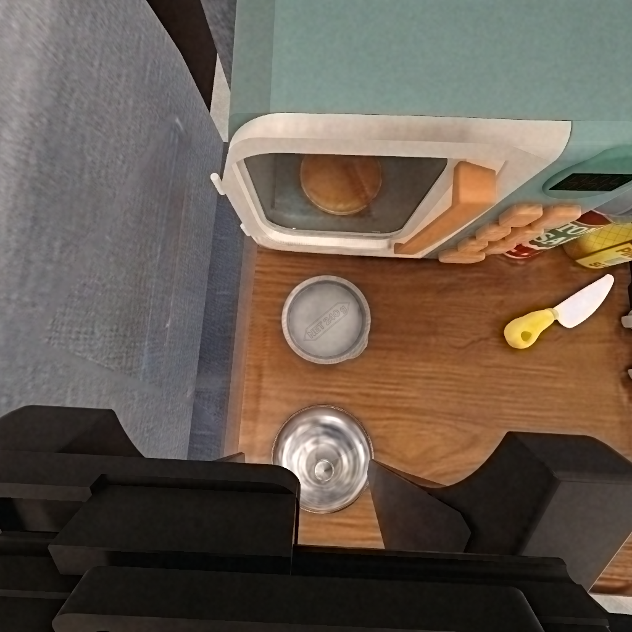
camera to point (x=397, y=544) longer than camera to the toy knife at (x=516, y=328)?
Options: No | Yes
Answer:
No
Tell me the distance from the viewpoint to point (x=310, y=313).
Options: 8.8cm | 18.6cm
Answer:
18.6cm
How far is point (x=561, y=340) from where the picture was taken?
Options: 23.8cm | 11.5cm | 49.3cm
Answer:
23.8cm
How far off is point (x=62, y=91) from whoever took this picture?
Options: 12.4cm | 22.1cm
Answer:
22.1cm
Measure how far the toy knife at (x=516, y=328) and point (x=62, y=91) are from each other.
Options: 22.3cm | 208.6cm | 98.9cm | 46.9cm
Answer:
46.9cm
